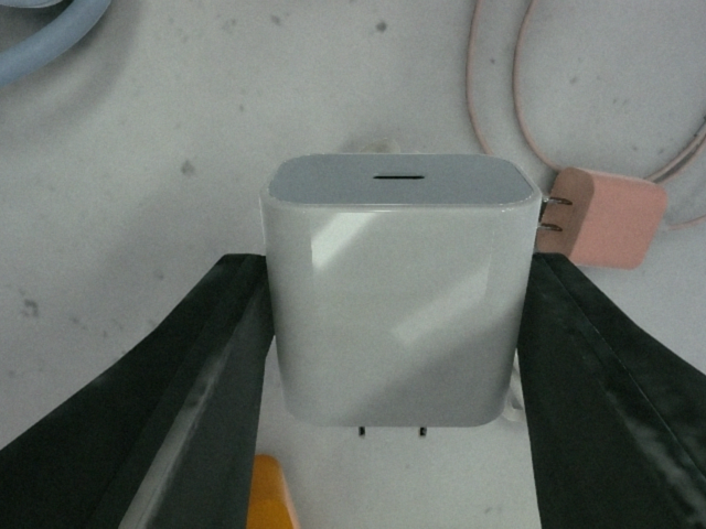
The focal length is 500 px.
Pick the nearer of the white plug charger seen at column 375, row 265 and the pink plug seen at column 608, row 217.
white plug charger
How far is the spot at column 368, row 170 from me, looking through this camera in centimetres? A rough figure will do.
8
How far from the camera would you say the spot at column 449, row 100 is in centimetres? A rough figure will do.
21
What's the camera's distance to the spot at column 500, row 150 in centimetres? A rough figure will do.
23
Is the camera more than 5cm away from the spot at column 485, row 402? Write 1 for yes and 0 for no.
1
